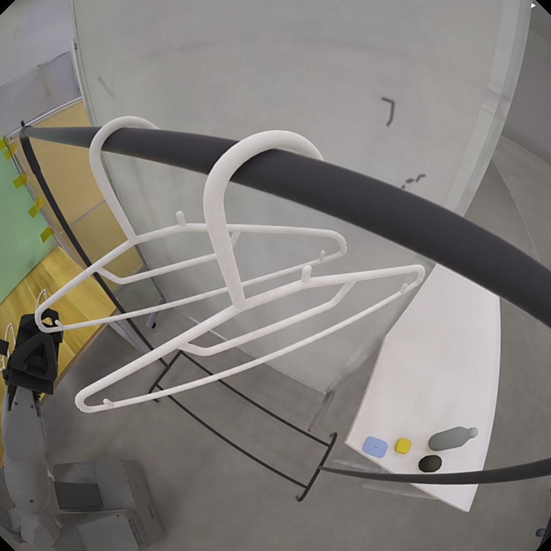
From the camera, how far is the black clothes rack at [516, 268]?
5.8 centimeters
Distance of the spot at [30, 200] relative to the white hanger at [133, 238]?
139.5 centimeters
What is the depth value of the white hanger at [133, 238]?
19.2 centimeters
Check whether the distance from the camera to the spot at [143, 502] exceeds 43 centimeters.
yes
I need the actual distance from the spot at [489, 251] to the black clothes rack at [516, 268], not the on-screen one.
1.2 centimeters
